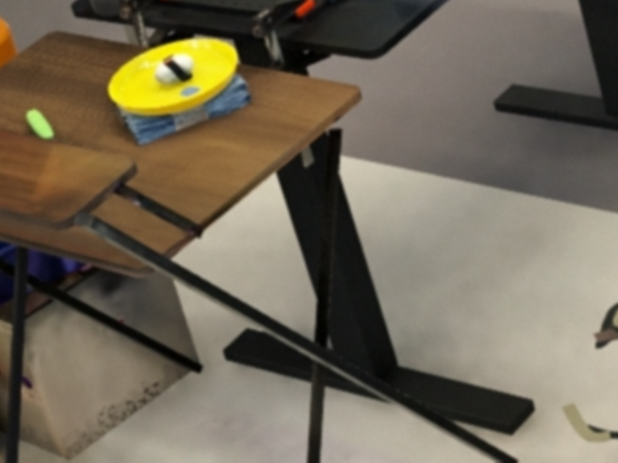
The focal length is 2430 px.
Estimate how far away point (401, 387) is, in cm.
380.7
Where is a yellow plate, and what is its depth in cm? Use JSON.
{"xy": [132, 85], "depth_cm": 339.5}
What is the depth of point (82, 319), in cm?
386.7
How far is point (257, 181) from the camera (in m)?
3.148
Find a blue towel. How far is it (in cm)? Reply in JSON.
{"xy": [236, 88], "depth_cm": 333.4}
